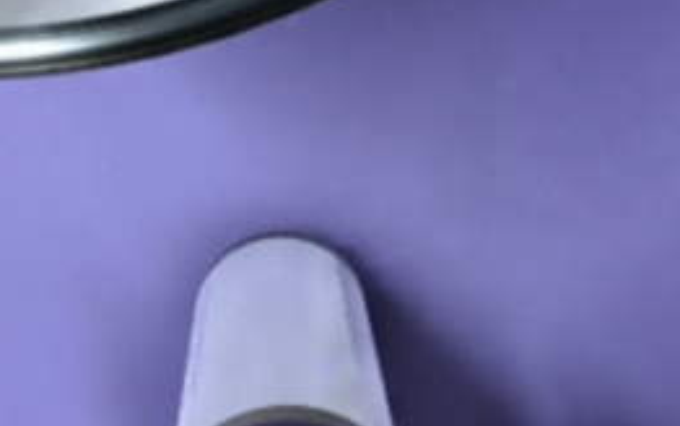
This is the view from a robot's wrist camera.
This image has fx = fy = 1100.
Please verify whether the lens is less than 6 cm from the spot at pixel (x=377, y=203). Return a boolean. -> False
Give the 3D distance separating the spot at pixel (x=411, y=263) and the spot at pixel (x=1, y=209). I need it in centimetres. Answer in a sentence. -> I'd say 6.0 cm.
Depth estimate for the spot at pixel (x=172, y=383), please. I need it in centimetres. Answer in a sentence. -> I'd say 16.5 cm.
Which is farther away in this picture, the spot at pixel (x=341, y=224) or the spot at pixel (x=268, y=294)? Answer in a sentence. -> It would be the spot at pixel (x=341, y=224).
